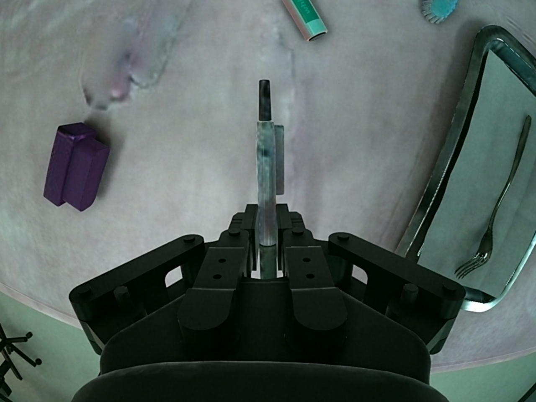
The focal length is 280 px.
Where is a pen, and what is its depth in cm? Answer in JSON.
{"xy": [266, 193], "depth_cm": 14.5}
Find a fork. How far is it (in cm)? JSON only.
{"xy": [484, 252], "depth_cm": 20.0}
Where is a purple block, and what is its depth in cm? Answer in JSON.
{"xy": [74, 165], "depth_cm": 17.0}
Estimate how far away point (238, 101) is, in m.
0.185
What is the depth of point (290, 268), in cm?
8.0
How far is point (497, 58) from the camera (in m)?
0.154
